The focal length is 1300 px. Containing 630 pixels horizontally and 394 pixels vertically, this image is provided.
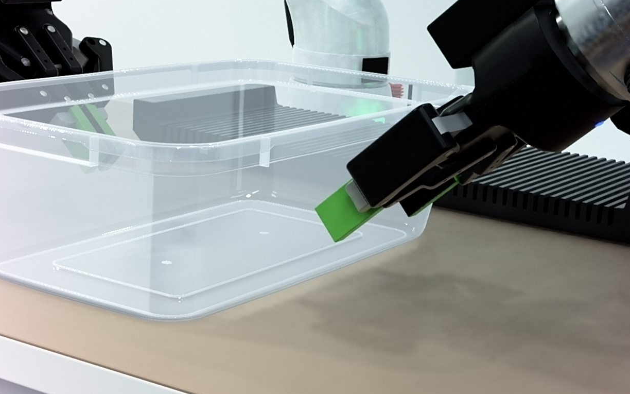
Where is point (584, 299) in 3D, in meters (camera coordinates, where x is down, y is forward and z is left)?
(0.060, 0.766, -0.159)

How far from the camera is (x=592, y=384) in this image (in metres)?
0.627

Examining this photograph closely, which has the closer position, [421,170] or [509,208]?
[421,170]

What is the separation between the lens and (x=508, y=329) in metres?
0.702

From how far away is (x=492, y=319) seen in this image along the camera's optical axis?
719mm

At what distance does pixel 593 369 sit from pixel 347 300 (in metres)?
0.152

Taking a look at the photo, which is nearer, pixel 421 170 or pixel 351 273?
pixel 421 170

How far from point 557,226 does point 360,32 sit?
1.892ft

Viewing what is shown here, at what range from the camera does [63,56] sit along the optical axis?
0.881m

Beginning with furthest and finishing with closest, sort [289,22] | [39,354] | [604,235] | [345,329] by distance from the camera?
[289,22] > [604,235] > [345,329] > [39,354]

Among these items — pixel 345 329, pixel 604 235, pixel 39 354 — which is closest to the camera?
pixel 39 354

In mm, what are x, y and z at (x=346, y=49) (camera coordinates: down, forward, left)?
(-164, 1450, -35)

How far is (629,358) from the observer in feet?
2.187

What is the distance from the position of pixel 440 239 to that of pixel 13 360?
0.338m

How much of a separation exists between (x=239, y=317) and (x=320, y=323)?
4.4 centimetres

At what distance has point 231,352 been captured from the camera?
64.2 centimetres

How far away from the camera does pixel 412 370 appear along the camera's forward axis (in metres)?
0.631

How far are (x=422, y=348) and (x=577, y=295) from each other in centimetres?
15.0

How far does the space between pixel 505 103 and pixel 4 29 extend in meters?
0.378

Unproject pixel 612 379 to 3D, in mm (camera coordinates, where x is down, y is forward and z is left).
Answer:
(89, 635, -146)

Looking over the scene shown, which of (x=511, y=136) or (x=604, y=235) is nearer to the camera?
(x=511, y=136)

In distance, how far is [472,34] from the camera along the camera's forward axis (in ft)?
2.202

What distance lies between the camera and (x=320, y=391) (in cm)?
59.8
